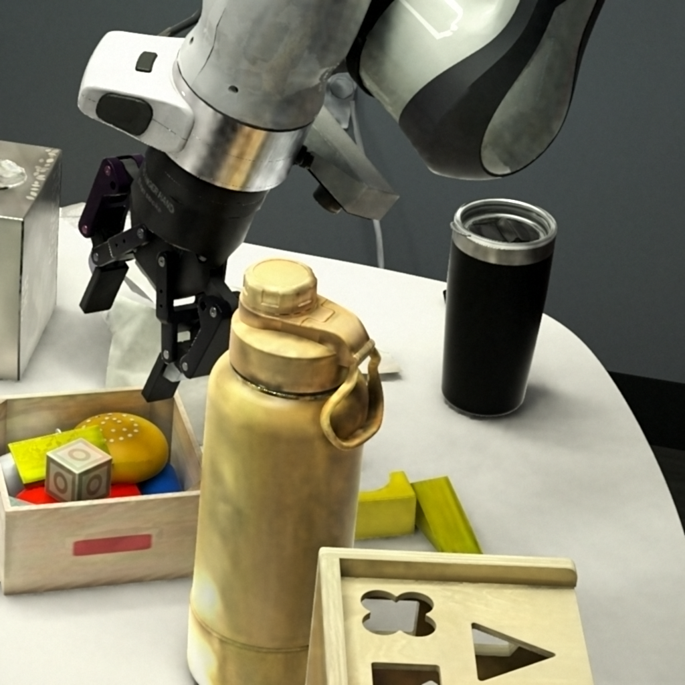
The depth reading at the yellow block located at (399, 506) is 147 cm.
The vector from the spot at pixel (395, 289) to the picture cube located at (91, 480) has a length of 44 cm.
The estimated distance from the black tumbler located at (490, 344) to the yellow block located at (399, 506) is 16 cm.
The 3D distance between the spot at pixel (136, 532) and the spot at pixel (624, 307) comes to 159 cm.
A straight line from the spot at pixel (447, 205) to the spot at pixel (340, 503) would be 165 cm long.
